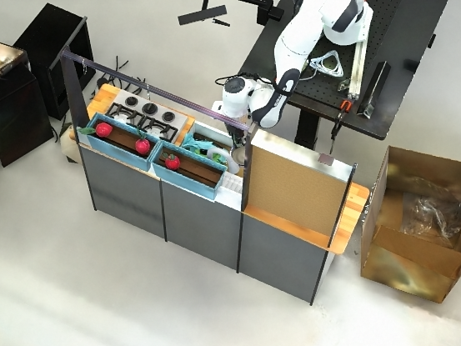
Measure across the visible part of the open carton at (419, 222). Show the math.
True size ≈ 58.1 cm
Edges: (404, 291), (435, 155)
Apparent size = sqrt((435 - 404)^2 + (291 - 155)^2) = 139 px
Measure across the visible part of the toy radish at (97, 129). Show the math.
True size ≈ 12.4 cm
Edges: (76, 129), (111, 129)
Apparent size = 111 - 76 = 35 px
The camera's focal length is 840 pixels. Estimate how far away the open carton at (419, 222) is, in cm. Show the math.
Depth = focal length * true size / apparent size = 840 * 58.1 / 139 = 351.1 cm
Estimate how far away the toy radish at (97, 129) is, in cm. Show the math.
Depth = focal length * true size / apparent size = 840 * 12.4 / 35 = 297.6 cm
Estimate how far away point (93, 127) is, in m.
3.025
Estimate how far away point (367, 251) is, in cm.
355.3
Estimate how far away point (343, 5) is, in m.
2.578
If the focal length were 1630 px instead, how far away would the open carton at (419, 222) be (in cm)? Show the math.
Depth = focal length * true size / apparent size = 1630 * 58.1 / 139 = 681.3 cm
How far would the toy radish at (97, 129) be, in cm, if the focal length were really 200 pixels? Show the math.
Depth = focal length * true size / apparent size = 200 * 12.4 / 35 = 70.9 cm
